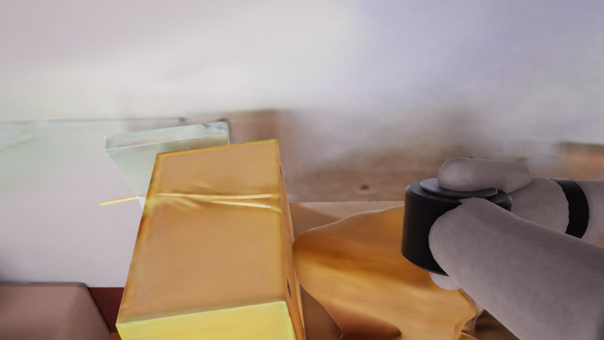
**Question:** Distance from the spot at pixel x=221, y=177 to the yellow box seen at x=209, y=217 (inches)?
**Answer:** 3.9 inches

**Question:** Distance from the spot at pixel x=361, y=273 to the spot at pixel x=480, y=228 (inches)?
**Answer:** 17.4 inches

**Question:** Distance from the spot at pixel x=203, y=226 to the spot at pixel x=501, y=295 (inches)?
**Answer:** 21.5 inches

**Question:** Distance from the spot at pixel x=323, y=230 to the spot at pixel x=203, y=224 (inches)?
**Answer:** 9.1 inches

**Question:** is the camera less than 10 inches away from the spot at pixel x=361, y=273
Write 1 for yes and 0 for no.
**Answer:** 0

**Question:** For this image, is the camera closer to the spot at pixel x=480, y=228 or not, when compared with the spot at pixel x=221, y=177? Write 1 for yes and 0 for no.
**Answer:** 1

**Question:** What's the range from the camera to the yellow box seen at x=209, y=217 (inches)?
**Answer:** 31.0 inches

